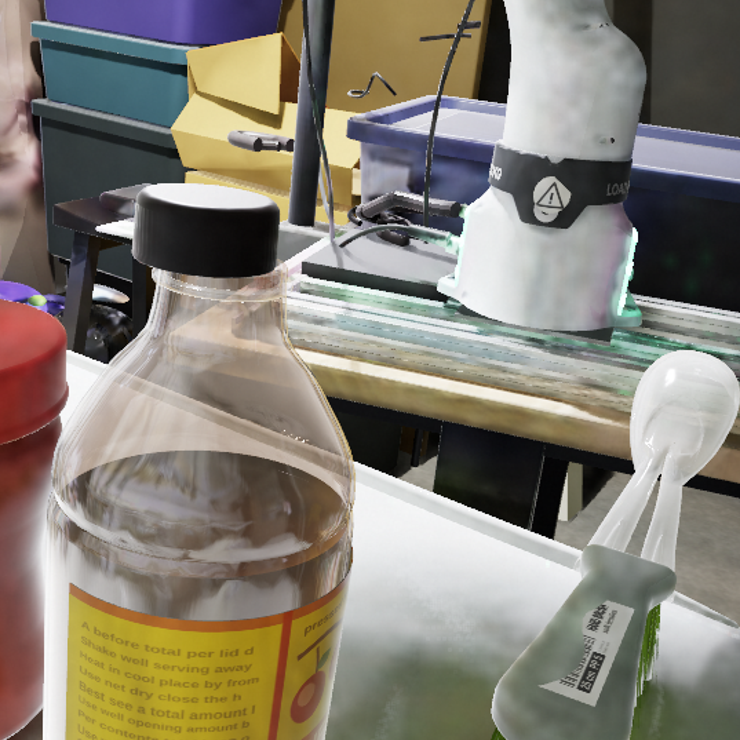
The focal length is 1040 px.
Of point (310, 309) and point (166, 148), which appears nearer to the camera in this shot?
point (310, 309)

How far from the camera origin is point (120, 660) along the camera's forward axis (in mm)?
207

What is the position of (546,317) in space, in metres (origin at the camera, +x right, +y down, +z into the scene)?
(0.149, -0.044, 0.878)

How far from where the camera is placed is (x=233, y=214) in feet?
0.64

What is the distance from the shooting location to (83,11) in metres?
2.40

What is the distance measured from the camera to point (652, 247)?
111.6cm

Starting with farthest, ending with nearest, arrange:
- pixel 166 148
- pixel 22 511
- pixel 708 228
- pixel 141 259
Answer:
1. pixel 166 148
2. pixel 708 228
3. pixel 22 511
4. pixel 141 259

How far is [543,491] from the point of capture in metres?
1.58

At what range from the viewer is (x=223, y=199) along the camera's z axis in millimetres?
204

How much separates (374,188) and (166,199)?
40.02 inches

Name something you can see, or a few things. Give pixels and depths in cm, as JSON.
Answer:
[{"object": "clear bottle", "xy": [163, 445], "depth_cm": 19.9}]

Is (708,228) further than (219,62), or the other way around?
(219,62)

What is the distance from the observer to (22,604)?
30.0 cm

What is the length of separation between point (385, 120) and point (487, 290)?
0.44 m

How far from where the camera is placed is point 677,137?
4.634ft

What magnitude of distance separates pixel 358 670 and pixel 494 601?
0.252 ft

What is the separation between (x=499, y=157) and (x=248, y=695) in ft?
2.38

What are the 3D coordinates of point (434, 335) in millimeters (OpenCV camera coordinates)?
(56, -30, 896)
